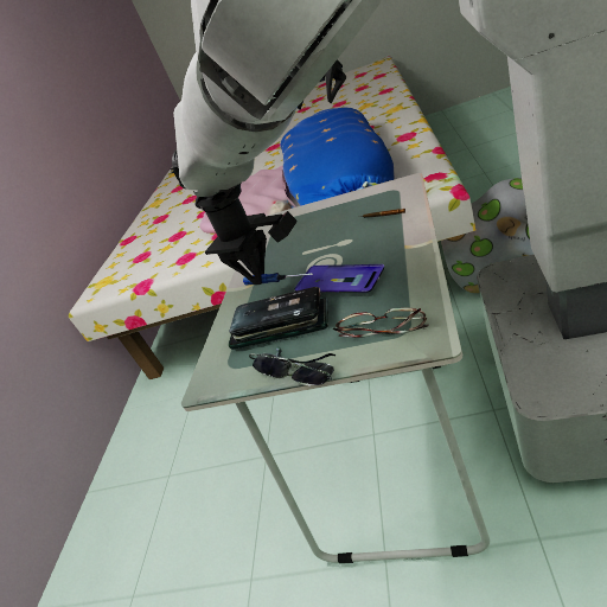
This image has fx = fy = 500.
the dark sunglasses at pixel (x=275, y=366) distance from lens: 72.1 cm
sensor-to-black phone at pixel (x=323, y=324) distance: 75.2 cm
distance between the dark sunglasses at pixel (x=275, y=366) and the red framed eyeglasses at pixel (x=358, y=320): 13.8 cm
Euclidean the black disassembled smartphone at pixel (x=310, y=306)–the spot at (x=465, y=449): 62.4 cm
